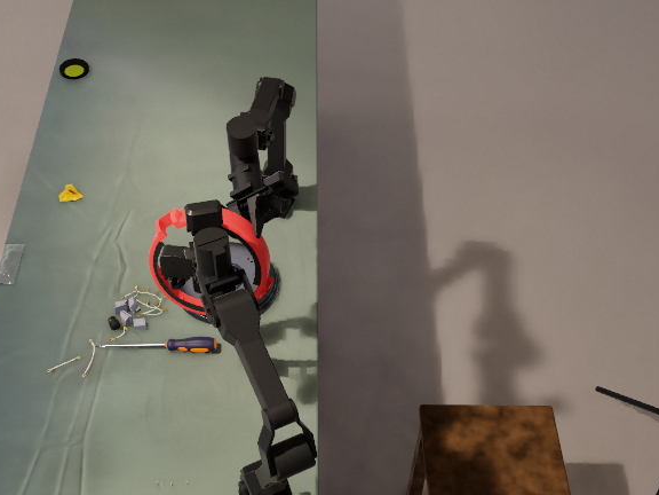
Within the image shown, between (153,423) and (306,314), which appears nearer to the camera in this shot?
(153,423)

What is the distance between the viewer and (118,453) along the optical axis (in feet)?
6.41

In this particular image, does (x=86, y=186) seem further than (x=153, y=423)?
Yes

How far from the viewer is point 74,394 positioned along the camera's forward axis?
6.706 ft

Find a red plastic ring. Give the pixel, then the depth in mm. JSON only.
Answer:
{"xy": [235, 221], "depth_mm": 1763}

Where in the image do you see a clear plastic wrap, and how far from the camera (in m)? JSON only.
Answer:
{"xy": [4, 273], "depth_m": 2.248}

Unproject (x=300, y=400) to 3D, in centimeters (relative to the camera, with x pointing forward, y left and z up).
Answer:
(206.0, 6.2, -32.3)

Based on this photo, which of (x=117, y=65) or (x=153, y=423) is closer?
(x=153, y=423)

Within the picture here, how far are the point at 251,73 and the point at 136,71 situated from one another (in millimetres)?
330

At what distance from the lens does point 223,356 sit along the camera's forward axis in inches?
83.78

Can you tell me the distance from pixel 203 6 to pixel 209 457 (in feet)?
5.28

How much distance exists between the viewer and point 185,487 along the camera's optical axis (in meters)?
1.91

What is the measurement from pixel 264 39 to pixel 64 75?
0.60m

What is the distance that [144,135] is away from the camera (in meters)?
2.61

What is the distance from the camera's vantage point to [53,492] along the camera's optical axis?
6.198ft

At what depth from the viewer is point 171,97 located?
107.40 inches

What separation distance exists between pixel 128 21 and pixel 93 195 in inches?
30.10

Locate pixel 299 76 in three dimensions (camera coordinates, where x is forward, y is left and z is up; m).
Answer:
(2.820, 0.088, 0.495)

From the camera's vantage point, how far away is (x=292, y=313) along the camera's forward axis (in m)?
2.22
